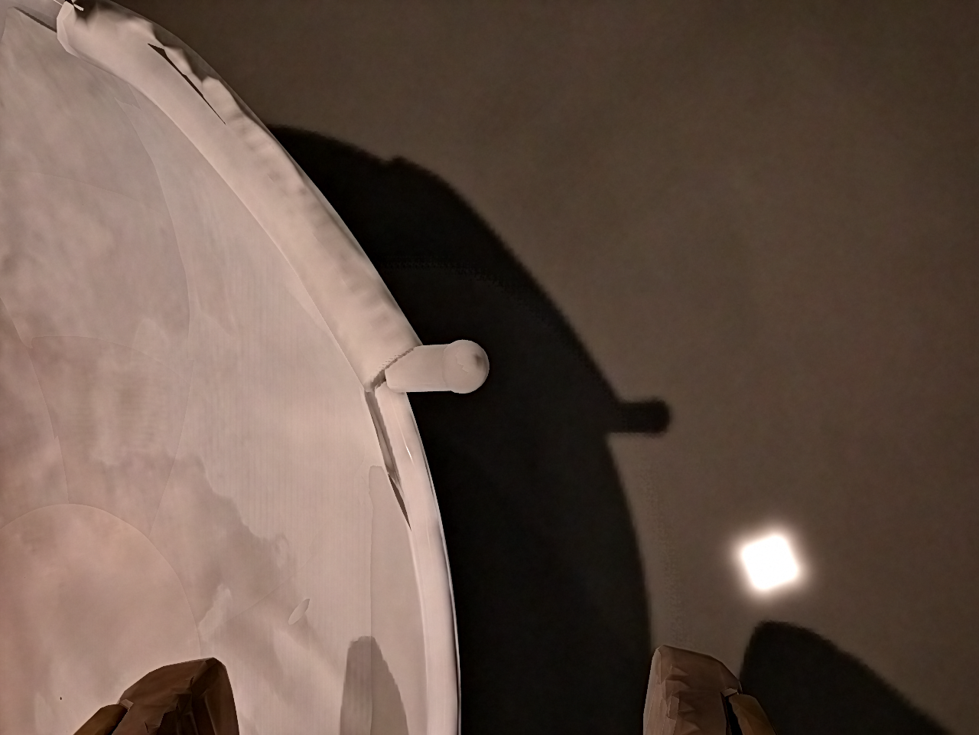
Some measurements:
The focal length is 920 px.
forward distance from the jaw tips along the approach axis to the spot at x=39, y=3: 60 mm.
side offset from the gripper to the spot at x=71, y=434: 110 mm left.
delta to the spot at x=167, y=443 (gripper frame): 77 mm left, 10 mm up, 88 mm forward.
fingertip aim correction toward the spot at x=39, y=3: 82 mm left, 118 mm up.
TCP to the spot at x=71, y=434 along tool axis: 103 mm.
